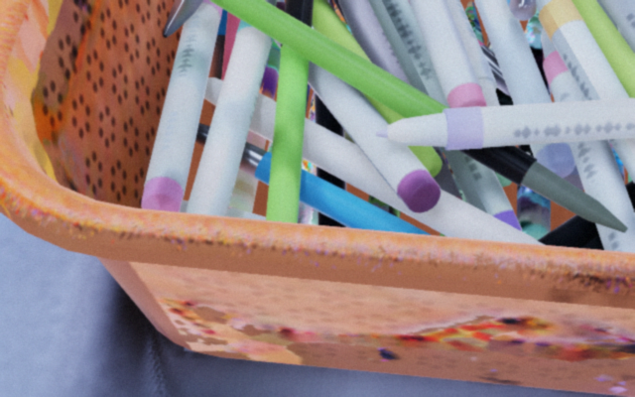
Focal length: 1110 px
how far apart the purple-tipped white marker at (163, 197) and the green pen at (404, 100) 0.075 meters.
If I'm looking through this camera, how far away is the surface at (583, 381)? 0.285 meters.
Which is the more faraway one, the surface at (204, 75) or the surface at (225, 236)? The surface at (204, 75).
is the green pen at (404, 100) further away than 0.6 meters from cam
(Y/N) N.
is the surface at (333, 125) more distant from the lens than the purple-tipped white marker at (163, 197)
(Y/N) Y.
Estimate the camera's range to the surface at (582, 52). 0.323 meters.
